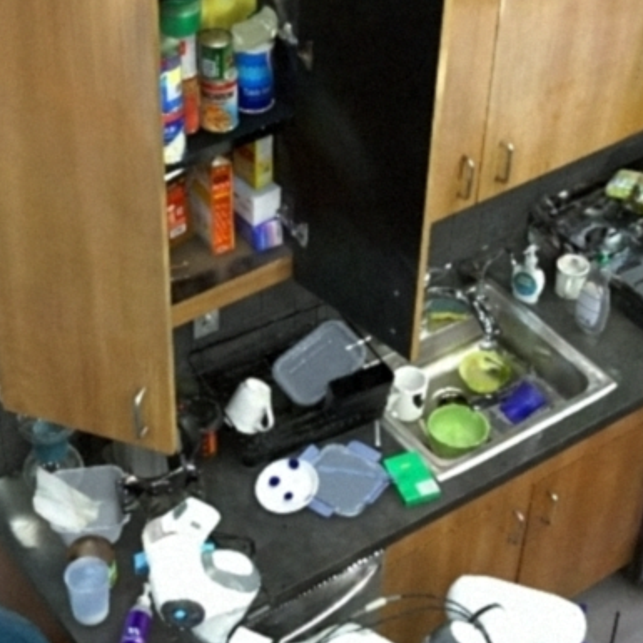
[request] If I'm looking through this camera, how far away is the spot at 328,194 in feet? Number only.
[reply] 9.7
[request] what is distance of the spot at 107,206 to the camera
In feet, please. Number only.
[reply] 8.1
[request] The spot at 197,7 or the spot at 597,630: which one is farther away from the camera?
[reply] spot at 597,630
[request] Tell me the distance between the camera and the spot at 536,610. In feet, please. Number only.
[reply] 9.3
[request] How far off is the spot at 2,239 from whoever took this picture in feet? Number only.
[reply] 8.5
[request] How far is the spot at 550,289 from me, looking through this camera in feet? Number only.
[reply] 13.1
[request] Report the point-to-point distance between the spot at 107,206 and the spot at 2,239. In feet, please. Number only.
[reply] 0.8
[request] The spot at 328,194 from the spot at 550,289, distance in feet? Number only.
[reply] 3.9
